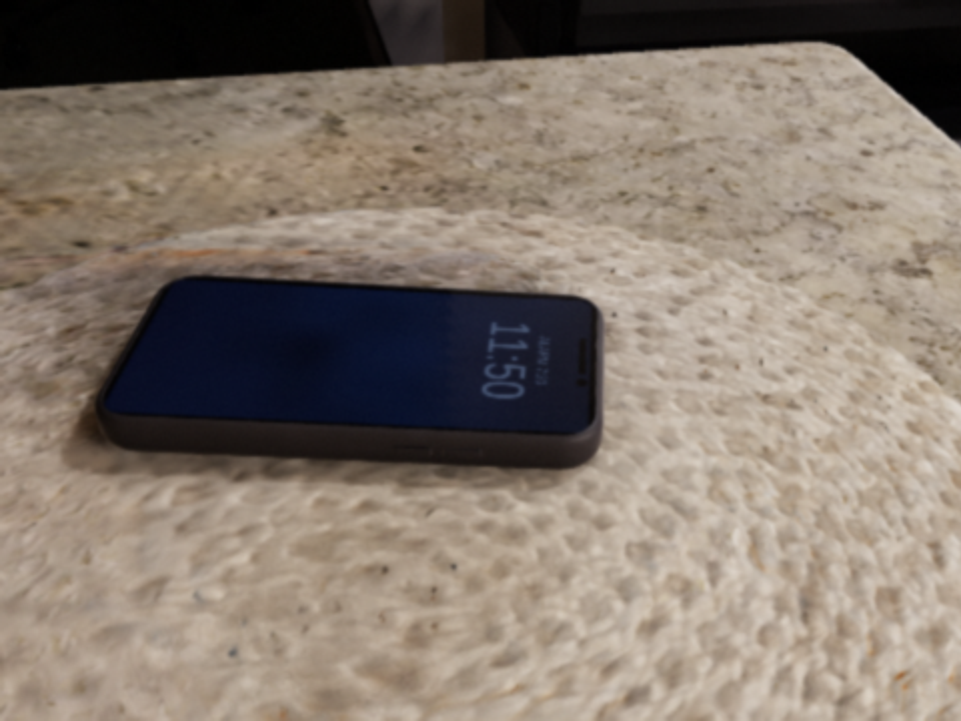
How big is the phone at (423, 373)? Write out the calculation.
True span ~ 14.4 cm
Edge pixels: (116, 360), (604, 382)
Span in the image = sqrt((604 - 116)**2 + (382 - 360)**2) = 488 px
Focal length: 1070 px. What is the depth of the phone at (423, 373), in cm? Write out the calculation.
Depth = focal length * true span / span in the image = 1070 * 14.4 / 488 = 31.6 cm
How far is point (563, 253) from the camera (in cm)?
40.2
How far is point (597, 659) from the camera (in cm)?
26.1
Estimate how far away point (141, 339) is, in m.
0.32
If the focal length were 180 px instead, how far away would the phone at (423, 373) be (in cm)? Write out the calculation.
Depth = focal length * true span / span in the image = 180 * 14.4 / 488 = 5.3 cm
